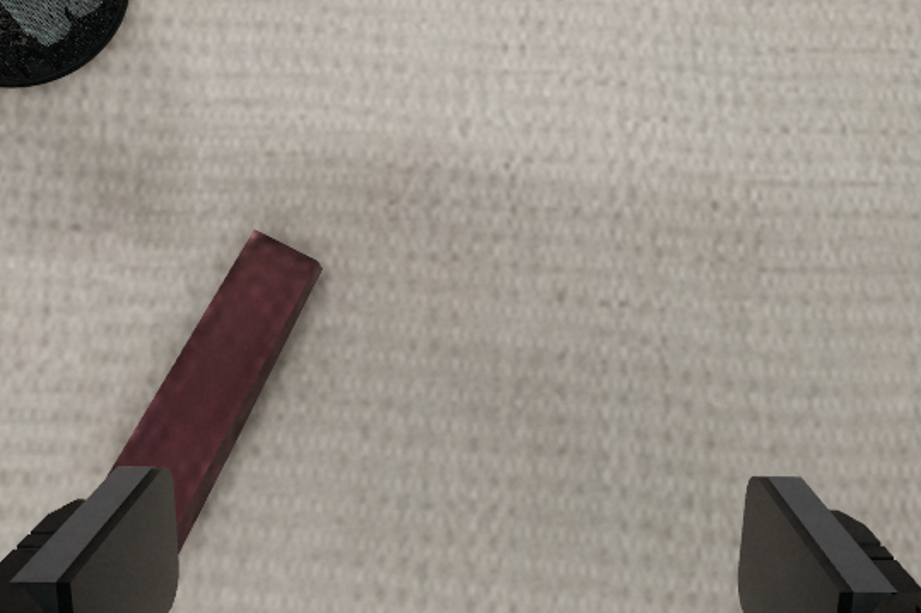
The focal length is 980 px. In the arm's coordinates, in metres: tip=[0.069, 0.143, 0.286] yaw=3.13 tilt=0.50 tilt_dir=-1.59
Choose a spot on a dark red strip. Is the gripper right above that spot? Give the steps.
Dark red strip: pixel (205, 383)
Going straight down, the gripper lands at: (460, 549)
Gap right in the image ≈ -0.091 m
Gap up in the image ≈ 0.056 m
Image right, in the arm's axes = (cos(yaw), sin(yaw)) = (cos(3.13), sin(3.13)) = (-1.000, 0.012)
Image up, in the arm's axes = (-sin(yaw), cos(yaw)) = (-0.012, -1.000)
Move = gap right × image right + gap up × image up = -0.091 × (-1.000, 0.012) + 0.056 × (-0.012, -1.000) = (0.090, -0.057) m
Target = tip + move = (0.069, 0.143) + (0.090, -0.057) = (0.159, 0.086) m
Length of the move = √(0.090² + (-0.057)²) = 0.107 m
Lined up (within 0.02 m)? 0.107 ≥ 0.02, so no
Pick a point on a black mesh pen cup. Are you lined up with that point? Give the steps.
Black mesh pen cup: pixel (14, 64)
Going straight down, the gripper lands at: (460, 549)
Gap right in the image ≈ -0.175 m
Gap up in the image ≈ 0.181 m
Image right, in the arm's axes = (cos(yaw), sin(yaw)) = (cos(3.13), sin(3.13)) = (-1.000, 0.012)
Image up, in the arm's axes = (-sin(yaw), cos(yaw)) = (-0.012, -1.000)
Move = gap right × image right + gap up × image up = -0.175 × (-1.000, 0.012) + 0.181 × (-0.012, -1.000) = (0.173, -0.183) m
Target = tip + move = (0.069, 0.143) + (0.173, -0.183) = (0.242, -0.040) m
Length of the move = √(0.173² + (-0.183)²) = 0.252 m
Lined up (within 0.02 m)? 0.252 ≥ 0.02, so no
